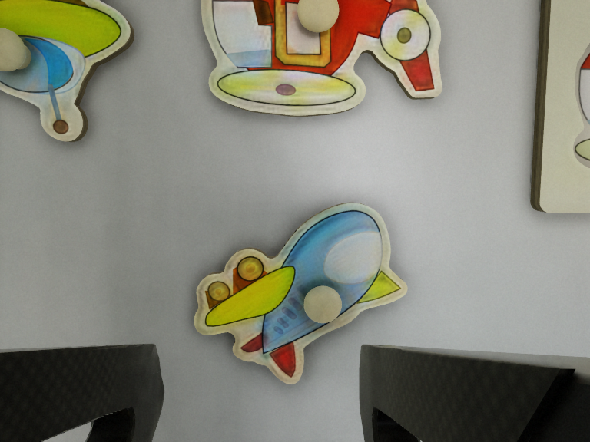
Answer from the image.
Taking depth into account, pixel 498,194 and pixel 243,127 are 9.5 centimetres apart.
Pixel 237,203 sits 14.4 centimetres from the camera.
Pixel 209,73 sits 13.9 centimetres from the camera.
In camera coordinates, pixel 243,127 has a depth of 14.1 centimetres.
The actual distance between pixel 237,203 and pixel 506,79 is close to 10.4 centimetres.
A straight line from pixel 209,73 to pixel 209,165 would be 3.2 centimetres long.
